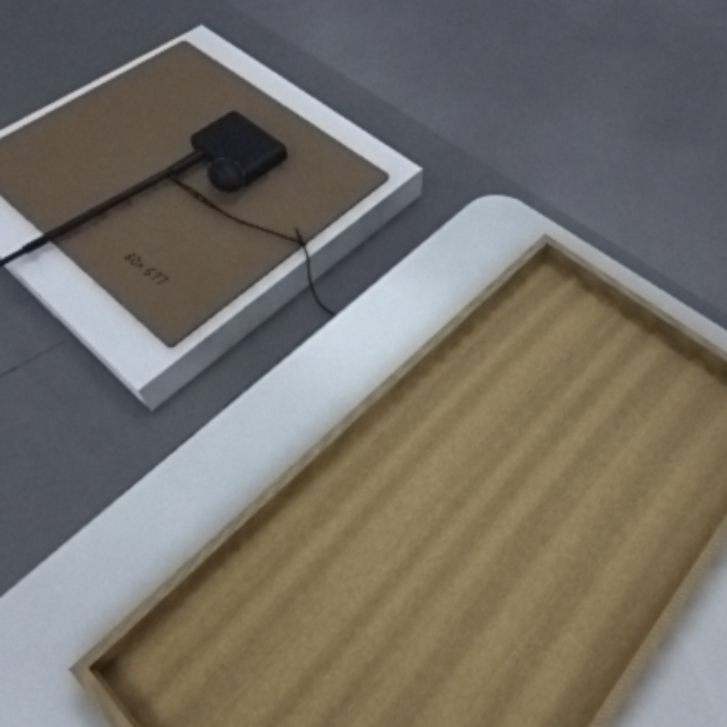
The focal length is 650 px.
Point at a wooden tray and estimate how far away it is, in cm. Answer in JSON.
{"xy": [387, 626], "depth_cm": 43.1}
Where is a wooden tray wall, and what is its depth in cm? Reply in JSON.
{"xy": [517, 269], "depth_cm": 57.8}
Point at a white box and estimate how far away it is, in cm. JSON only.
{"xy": [354, 226], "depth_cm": 156.4}
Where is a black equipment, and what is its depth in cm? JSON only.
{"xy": [236, 168], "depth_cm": 151.3}
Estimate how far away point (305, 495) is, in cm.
47.7
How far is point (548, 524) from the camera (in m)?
0.473
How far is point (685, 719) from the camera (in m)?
0.417
